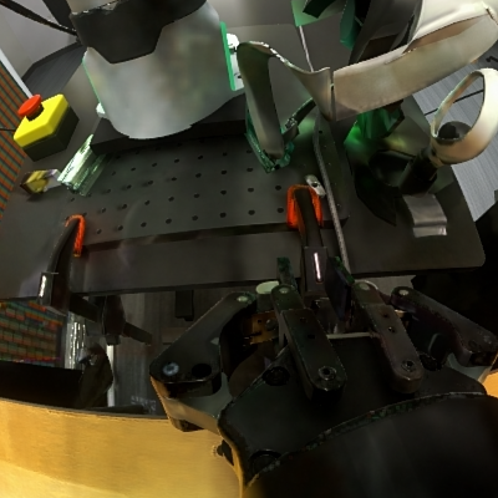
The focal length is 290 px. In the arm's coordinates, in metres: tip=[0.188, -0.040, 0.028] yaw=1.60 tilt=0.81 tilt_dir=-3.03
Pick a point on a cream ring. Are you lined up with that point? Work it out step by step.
Cream ring: at (455, 151)
Going straight down, the gripper lands at: (295, 314)
Error right in the image: about 0.122 m
Error up in the image: about 0.081 m
Image right, in the arm's axes = (cos(yaw), sin(yaw)) = (cos(1.60), sin(1.60)) = (-0.029, 1.000)
Image up, in the arm's axes = (-sin(yaw), cos(yaw)) = (-1.000, -0.029)
Move = error right * image right + error up * image up = 0.122 * (-0.029, 1.000) + 0.081 * (-1.000, -0.029) = (-0.085, 0.120) m
Goal = tip + move = (0.188, -0.040) + (-0.085, 0.120) = (0.103, 0.080) m
Length of the move = sqrt((-0.085)^2 + 0.120^2) = 0.147 m
Lined up (within 0.02 m)? 0.147 >= 0.02, so no
